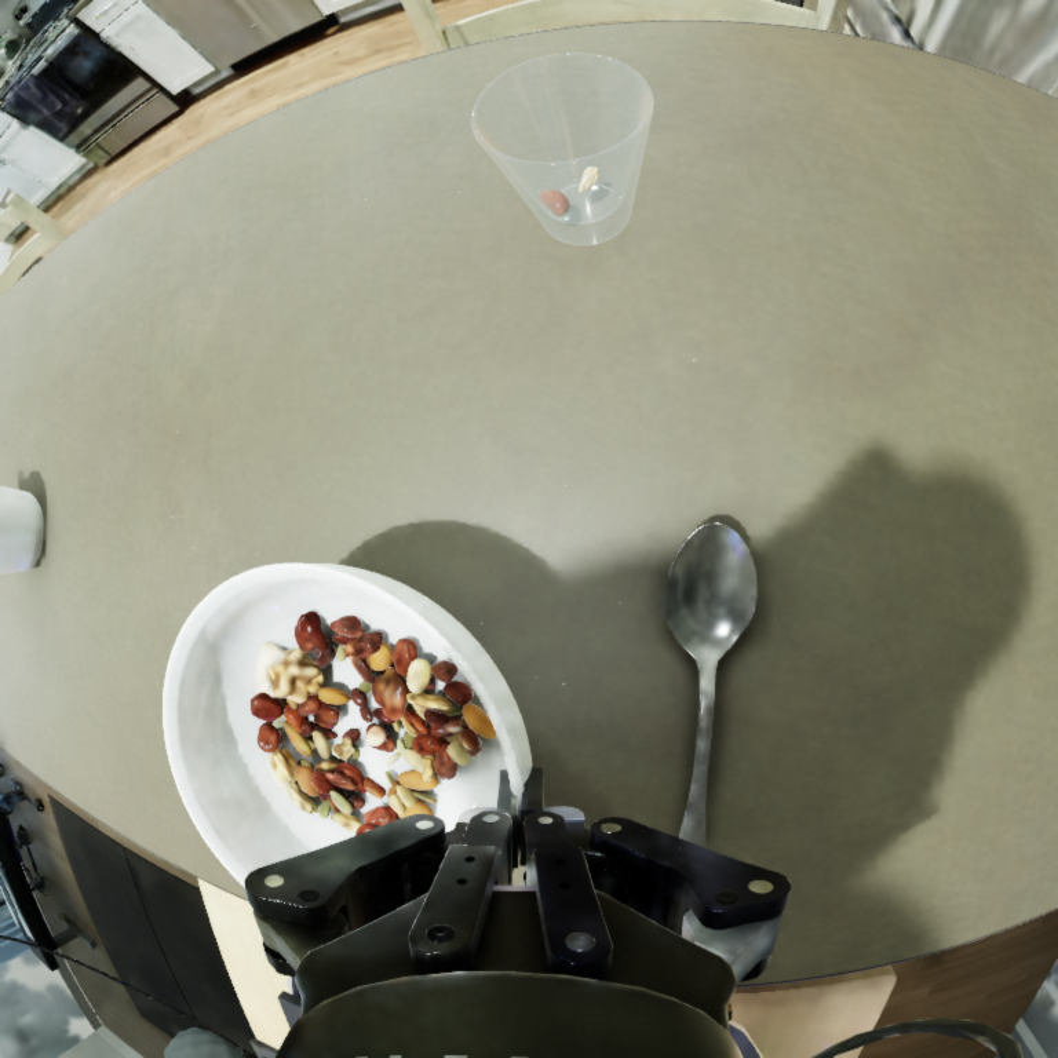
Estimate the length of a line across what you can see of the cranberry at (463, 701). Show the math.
Actual size ≈ 3.6 cm
Endpoints: (438, 661), (486, 738)
Size in the image = √((486 - 438)² + (738 - 661)²) = 91 px
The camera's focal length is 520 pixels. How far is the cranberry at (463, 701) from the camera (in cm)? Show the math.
Depth = focal length × actual size / size in the image = 520 × 3.6 / 91 = 20.6 cm
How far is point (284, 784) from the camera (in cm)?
21.4
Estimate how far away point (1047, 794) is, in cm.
17.2
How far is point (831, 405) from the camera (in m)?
0.22
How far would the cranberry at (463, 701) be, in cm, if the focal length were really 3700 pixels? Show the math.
Depth = focal length × actual size / size in the image = 3700 × 3.6 / 91 = 146.4 cm
